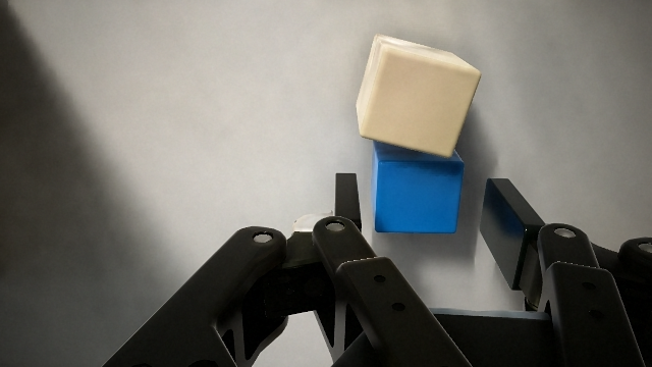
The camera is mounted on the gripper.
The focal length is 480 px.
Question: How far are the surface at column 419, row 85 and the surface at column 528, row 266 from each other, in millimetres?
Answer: 60 millimetres

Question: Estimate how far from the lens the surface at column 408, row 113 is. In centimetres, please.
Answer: 14.5 centimetres

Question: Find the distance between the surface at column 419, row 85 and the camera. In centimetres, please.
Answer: 14.2 centimetres

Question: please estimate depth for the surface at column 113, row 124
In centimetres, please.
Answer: 19.1 centimetres

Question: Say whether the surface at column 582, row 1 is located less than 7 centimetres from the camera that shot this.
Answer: No

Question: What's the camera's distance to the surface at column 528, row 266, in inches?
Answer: 5.2 inches

